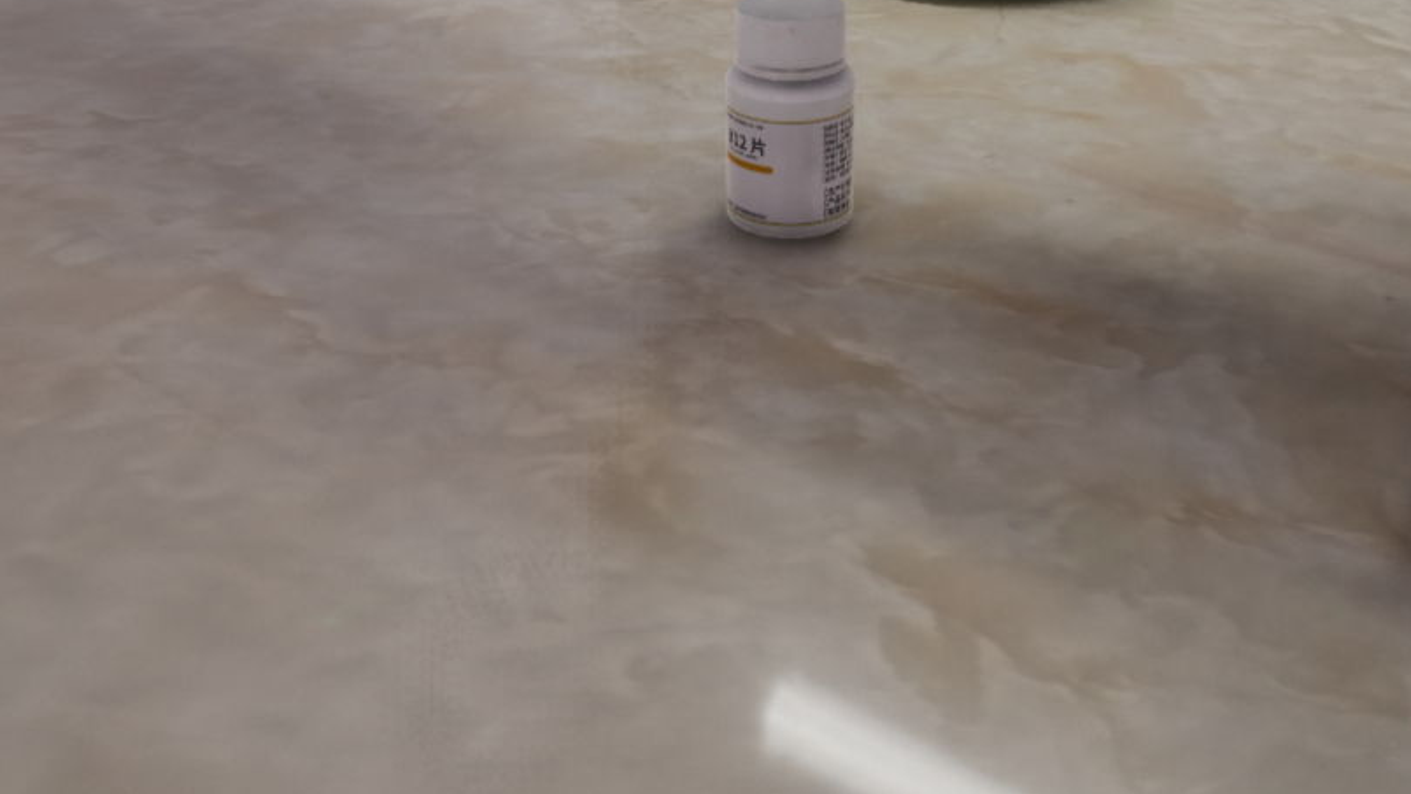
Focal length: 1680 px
<question>I need the width of the white pill bottle at (772, 170). Answer in a sentence.</question>
<answer>The white pill bottle at (772, 170) measures 1.3 in across.</answer>
<question>For this image, determine the depth of the white pill bottle at (772, 170). Answer in a sentence.</question>
<answer>The camera sees the white pill bottle at (772, 170) at a depth of 17.1 in.</answer>
